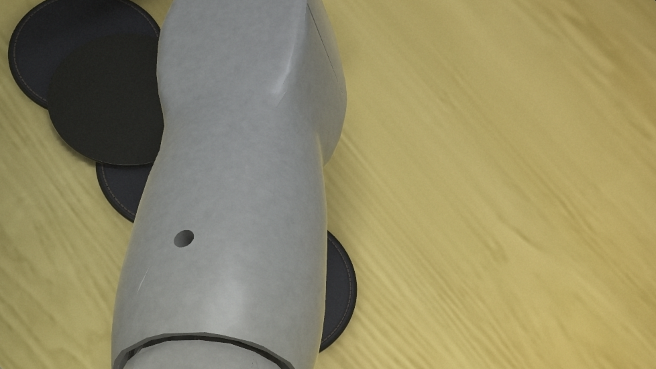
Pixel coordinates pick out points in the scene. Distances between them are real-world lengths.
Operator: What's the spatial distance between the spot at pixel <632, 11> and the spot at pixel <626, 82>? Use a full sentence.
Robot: The spot at pixel <632, 11> and the spot at pixel <626, 82> are 7.2 cm apart.
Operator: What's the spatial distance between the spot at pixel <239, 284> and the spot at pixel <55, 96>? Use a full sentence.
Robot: The spot at pixel <239, 284> and the spot at pixel <55, 96> are 34.7 cm apart.
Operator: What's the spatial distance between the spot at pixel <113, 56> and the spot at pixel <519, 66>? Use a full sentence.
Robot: The spot at pixel <113, 56> and the spot at pixel <519, 66> are 30.8 cm apart.
